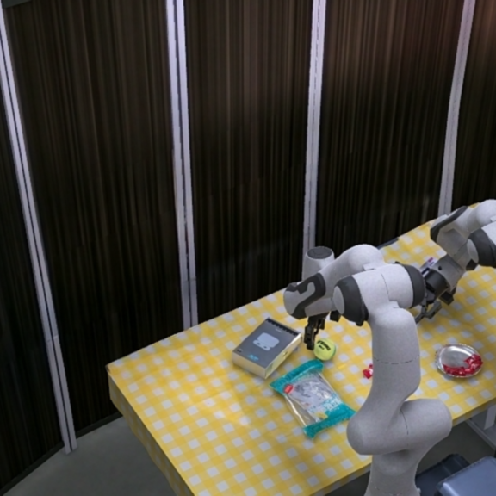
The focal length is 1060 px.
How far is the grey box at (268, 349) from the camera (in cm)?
325.6
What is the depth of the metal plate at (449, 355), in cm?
320.5
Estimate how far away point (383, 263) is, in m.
2.533
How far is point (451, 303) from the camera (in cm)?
335.4
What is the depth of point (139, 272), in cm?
354.2
